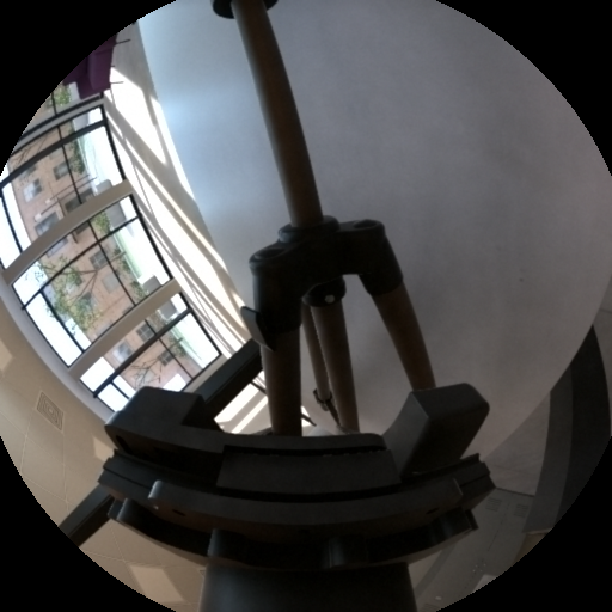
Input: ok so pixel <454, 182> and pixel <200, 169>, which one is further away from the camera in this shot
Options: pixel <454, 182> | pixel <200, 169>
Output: pixel <200, 169>
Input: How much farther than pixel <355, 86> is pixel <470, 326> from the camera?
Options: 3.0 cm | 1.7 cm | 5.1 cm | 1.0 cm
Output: 5.1 cm
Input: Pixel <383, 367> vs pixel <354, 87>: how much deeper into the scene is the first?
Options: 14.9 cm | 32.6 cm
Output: 14.9 cm
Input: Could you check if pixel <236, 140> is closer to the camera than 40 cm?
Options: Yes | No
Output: Yes
